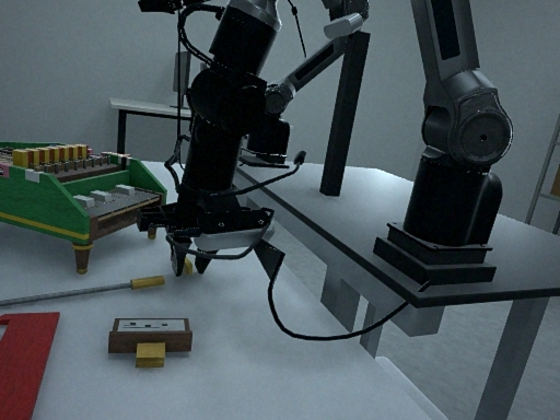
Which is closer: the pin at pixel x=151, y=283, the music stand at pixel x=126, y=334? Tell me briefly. The music stand.
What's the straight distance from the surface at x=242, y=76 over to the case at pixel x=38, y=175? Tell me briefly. It's about 10 inches.
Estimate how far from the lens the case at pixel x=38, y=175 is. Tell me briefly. Close to 19 inches.
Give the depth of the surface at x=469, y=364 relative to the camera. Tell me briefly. It's about 71 inches away.
